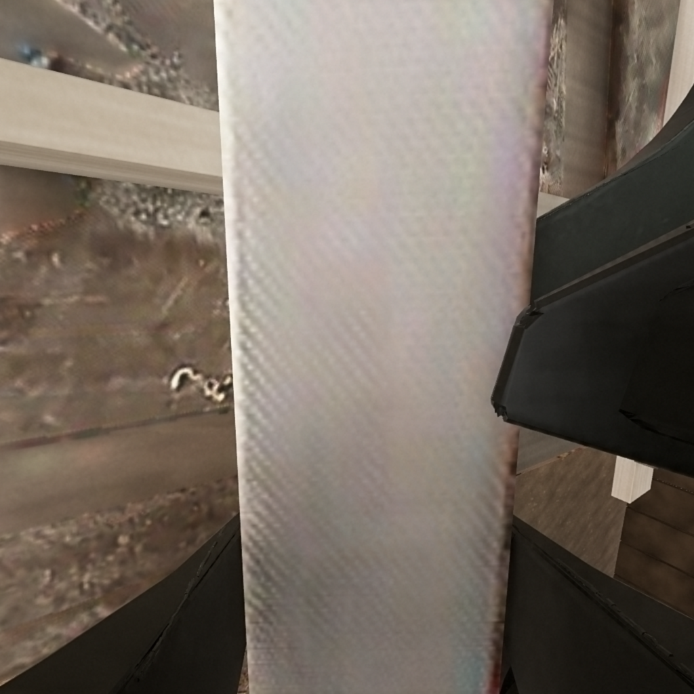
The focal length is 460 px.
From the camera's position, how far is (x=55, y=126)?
0.490 ft

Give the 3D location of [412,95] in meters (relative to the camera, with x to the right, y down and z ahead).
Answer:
(0.010, -0.040, 0.074)

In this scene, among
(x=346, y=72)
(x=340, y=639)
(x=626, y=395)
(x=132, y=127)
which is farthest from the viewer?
(x=132, y=127)

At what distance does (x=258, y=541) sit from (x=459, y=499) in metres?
0.040

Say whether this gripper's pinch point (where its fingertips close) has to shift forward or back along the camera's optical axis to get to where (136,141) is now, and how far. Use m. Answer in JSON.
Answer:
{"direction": "forward", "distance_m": 0.056}

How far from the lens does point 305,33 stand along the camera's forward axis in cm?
7.2

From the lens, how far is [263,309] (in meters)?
0.081

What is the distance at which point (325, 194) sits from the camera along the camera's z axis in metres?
0.077

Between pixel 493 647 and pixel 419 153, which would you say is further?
pixel 493 647

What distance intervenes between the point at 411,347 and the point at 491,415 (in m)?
0.020

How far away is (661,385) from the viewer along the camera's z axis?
45 mm

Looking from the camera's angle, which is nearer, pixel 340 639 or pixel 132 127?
pixel 340 639

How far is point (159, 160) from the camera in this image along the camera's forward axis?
169mm

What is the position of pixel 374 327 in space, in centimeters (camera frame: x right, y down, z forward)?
(0.5, -0.3, 8.2)

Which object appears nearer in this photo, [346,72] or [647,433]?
[647,433]

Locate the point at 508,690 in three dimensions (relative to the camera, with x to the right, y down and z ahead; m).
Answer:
(0.136, 0.288, 0.387)

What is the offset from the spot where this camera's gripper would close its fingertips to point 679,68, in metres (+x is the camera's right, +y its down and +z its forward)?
(0.350, -0.333, 0.384)

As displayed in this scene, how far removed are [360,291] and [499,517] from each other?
52 mm

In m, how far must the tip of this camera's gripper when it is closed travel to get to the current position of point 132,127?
0.149

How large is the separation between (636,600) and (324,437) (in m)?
0.053

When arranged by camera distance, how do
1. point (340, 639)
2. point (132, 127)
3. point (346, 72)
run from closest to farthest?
point (346, 72)
point (340, 639)
point (132, 127)

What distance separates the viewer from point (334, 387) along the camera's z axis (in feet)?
0.276

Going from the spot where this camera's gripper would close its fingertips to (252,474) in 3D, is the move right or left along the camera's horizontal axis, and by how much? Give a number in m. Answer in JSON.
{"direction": "left", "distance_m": 0.024}

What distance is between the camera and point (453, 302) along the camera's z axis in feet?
0.265

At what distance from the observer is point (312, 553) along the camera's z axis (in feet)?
0.300

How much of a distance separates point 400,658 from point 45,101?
18.6cm
